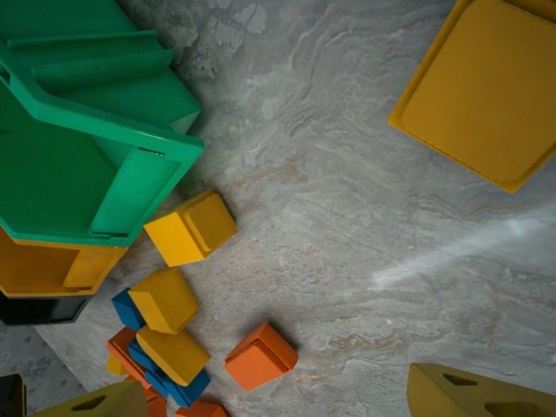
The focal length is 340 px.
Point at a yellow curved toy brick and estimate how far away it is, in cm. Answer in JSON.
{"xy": [164, 350], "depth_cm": 30.4}
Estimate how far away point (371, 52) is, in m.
0.13
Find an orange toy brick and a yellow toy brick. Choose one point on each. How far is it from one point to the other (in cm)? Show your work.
Orange toy brick: at (253, 361), depth ≈ 23.4 cm
Yellow toy brick: at (200, 228), depth ≈ 19.1 cm
Difference in the image plane ≈ 9.7 cm
Depth difference = 23.4 - 19.1 = 4.3 cm
Straight-line distance = sqrt(difference in the image plane^2 + depth difference^2) = sqrt(9.7^2 + 4.3^2) = 10.6 cm
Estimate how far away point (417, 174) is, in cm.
14.1
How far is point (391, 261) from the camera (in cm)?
16.8
